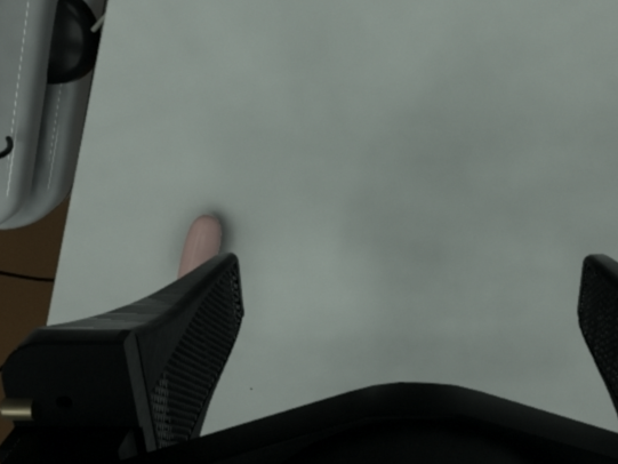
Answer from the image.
In this picture, how far from the camera is the spot at pixel (534, 210), in mm? Use a full sentence.

The depth of the spot at pixel (534, 210) is 232 millimetres.

I'd like the distance from the camera to the spot at pixel (328, 446). Use mm. Use a full sentence.

Looking through the camera, the spot at pixel (328, 446) is about 98 millimetres away.

Tell me whether the spot at pixel (67, 269) is closer to the camera than the spot at pixel (45, 426). Answer yes or no.

no

Looking at this photo, what's the depth of the spot at pixel (556, 108), in mm? Use a full sentence.

Looking through the camera, the spot at pixel (556, 108) is about 215 millimetres away.

From the camera's point of view, is the spot at pixel (81, 241) more than 100 millimetres away? Answer yes or no.

yes

How far apart, point to point, are the spot at pixel (67, 269) and the spot at pixel (257, 278), in mm? Use a full sentence.

A string stretched from the spot at pixel (67, 269) to the spot at pixel (257, 278) would measure 73 millimetres.

Estimate depth: the spot at pixel (257, 278). Use mm. Use a full sentence.

From where the picture was taken, the spot at pixel (257, 278) is about 259 millimetres away.

Length of the straight line joining the spot at pixel (81, 241) and the spot at pixel (328, 446), in mm? Use a full sentence.

Going straight from the spot at pixel (81, 241) to the spot at pixel (328, 446) covers 188 millimetres.

